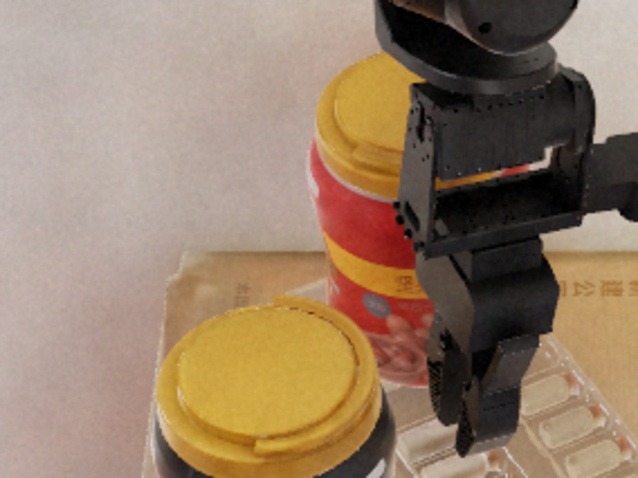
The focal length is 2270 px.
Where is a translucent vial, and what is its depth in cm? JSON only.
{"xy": [591, 456], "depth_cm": 144.9}
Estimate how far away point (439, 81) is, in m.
1.180
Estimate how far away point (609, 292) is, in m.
1.586
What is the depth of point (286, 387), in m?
1.254
